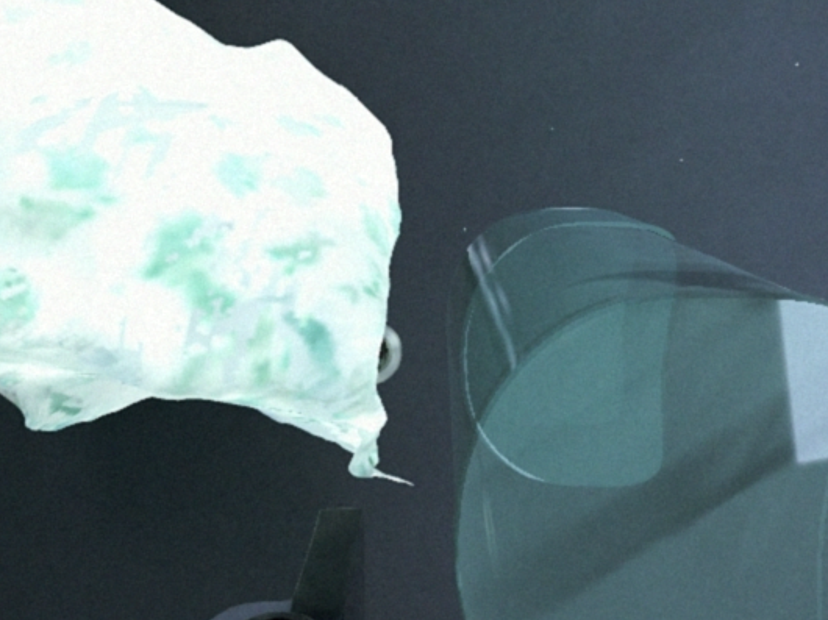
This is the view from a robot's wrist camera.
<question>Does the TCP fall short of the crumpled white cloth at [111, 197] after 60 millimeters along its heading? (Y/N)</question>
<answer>N</answer>
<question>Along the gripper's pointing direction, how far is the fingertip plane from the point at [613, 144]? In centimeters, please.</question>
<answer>Roughly 21.3 centimeters</answer>
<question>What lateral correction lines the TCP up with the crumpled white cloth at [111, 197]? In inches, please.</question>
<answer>Left by 3.7 inches</answer>
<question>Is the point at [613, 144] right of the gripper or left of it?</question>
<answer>Right</answer>
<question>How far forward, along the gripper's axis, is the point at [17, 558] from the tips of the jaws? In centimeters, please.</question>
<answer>Roughly 20.8 centimeters</answer>
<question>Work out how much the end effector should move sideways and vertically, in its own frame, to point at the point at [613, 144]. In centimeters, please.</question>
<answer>Right by 4.5 centimeters / up by 6.8 centimeters</answer>
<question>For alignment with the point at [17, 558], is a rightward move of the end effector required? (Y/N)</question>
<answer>N</answer>
